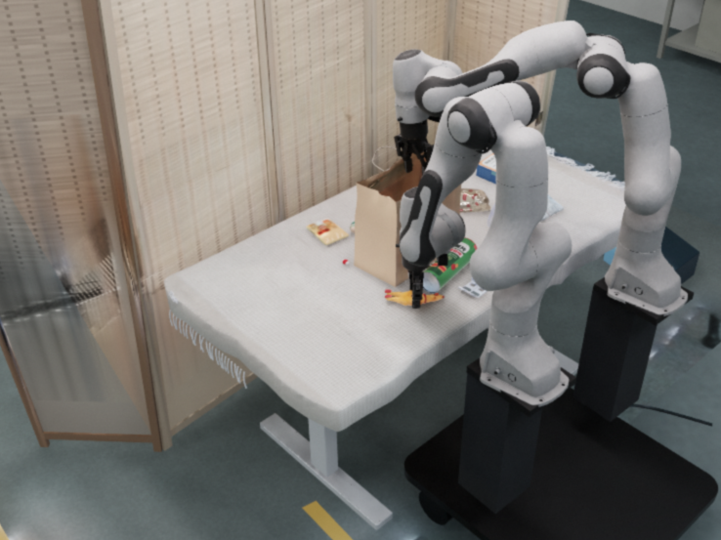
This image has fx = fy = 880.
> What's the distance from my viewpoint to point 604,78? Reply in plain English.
Its depth is about 2.04 m.
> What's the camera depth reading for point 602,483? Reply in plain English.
Around 2.62 m.
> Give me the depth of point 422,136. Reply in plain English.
2.35 m, roughly.
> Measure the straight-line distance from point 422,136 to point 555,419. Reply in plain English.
~1.07 m
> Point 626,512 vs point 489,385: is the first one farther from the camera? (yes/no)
Yes.
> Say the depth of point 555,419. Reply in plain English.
I'd estimate 2.83 m.
